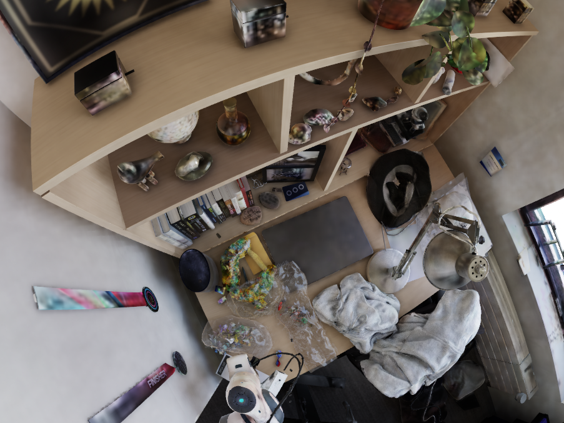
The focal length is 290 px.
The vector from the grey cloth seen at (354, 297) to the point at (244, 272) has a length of 396 mm.
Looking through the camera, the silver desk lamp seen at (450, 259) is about 533 mm away.
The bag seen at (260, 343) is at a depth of 906 mm.
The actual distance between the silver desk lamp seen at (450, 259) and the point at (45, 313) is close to 767 mm.
